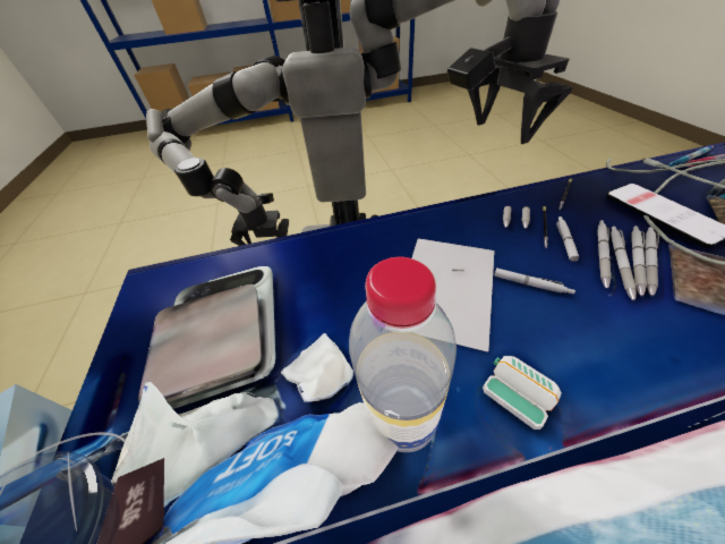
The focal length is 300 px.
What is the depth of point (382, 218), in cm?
53.0
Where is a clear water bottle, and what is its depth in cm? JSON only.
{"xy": [408, 368], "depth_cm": 14.7}
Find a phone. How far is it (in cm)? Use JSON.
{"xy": [662, 211], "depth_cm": 47.8}
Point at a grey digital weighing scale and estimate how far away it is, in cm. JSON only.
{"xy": [181, 360], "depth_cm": 33.5}
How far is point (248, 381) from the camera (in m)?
0.330
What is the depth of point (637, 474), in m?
0.238
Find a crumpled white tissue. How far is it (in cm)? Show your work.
Location: (322, 357)
Edge pixels: (298, 389), (342, 353)
Size in pixels = sqrt((342 - 298)^2 + (389 - 353)^2) = 57 px
Real size: about 6.0 cm
Depth = focal length * real size / size in pixels = 300 * 6.0 / 57 = 31.6 cm
